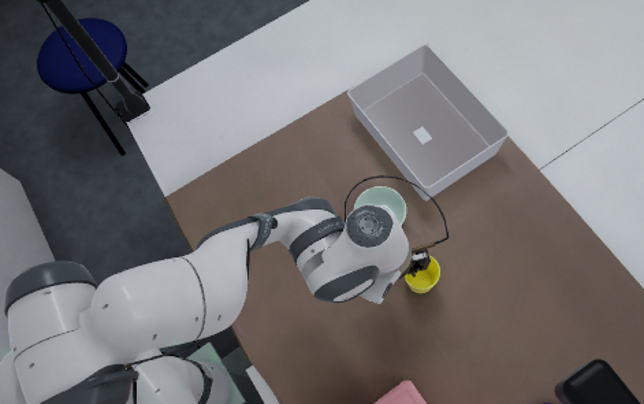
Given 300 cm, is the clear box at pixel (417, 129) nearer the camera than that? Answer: Yes
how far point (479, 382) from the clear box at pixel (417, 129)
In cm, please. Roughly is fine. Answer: ~61 cm
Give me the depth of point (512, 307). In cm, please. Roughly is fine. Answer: ~118 cm
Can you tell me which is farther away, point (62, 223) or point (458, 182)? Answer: Point (62, 223)
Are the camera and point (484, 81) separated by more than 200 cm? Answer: No
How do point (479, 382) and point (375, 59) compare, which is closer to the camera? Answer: Point (479, 382)
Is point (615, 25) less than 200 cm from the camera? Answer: Yes
